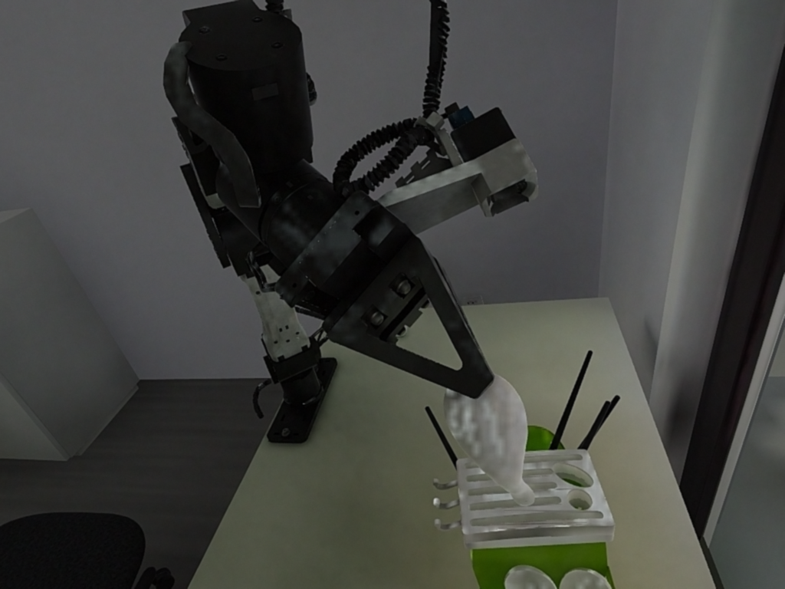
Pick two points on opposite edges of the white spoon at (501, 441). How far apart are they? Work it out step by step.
True size ~ 3.3 cm
Edges: (467, 454), (527, 433)
Size in pixels = sqrt((527 - 467)**2 + (454 - 433)**2) = 64 px
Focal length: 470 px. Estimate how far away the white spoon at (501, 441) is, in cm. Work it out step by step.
Distance = focal length * true size / size in pixels = 470 * 3.3 / 64 = 24.2 cm
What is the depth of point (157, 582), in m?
1.316
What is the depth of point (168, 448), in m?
1.816
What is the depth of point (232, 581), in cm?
58.6
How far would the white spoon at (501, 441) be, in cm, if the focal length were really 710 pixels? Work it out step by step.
Distance = focal length * true size / size in pixels = 710 * 3.3 / 64 = 36.6 cm
